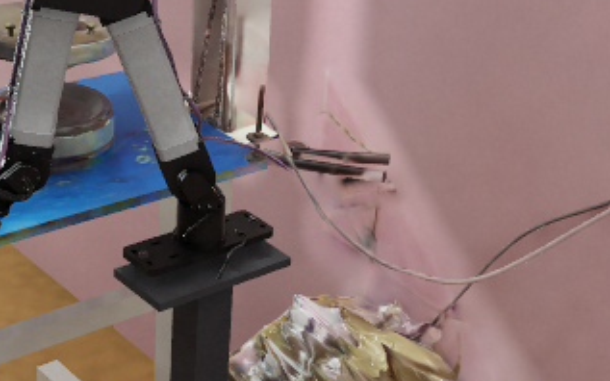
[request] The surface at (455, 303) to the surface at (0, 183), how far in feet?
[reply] 3.0 ft
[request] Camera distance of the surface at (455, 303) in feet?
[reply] 7.4 ft
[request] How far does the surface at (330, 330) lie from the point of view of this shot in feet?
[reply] 7.5 ft
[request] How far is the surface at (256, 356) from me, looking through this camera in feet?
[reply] 7.5 ft
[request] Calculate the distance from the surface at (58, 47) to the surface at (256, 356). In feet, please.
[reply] 2.9 ft
